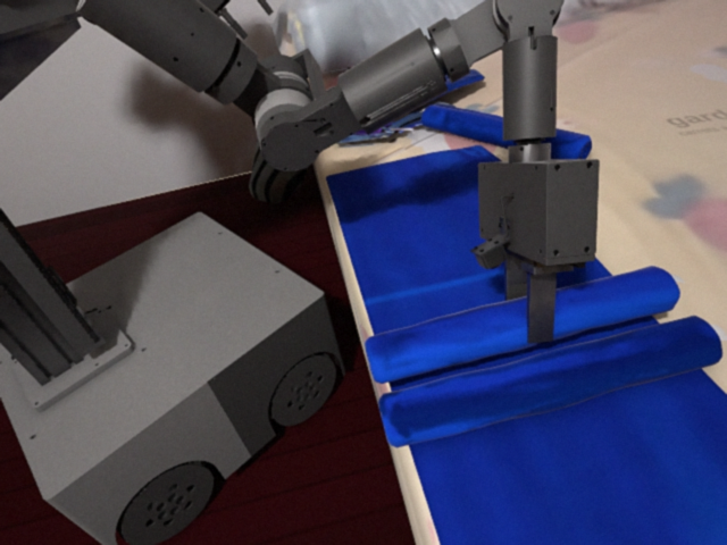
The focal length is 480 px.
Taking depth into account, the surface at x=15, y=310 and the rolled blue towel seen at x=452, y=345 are 29.8in apart.
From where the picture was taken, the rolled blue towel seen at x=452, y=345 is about 18.1in away.
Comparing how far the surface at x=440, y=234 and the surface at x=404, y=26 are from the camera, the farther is the surface at x=404, y=26.
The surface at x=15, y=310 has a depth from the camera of 31.9in.
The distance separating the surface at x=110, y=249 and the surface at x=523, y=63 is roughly 70.5in.
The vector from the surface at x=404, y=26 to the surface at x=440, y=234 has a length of 32.1in.
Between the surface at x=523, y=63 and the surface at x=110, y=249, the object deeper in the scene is the surface at x=110, y=249.
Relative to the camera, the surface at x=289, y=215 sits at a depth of 71.8in.
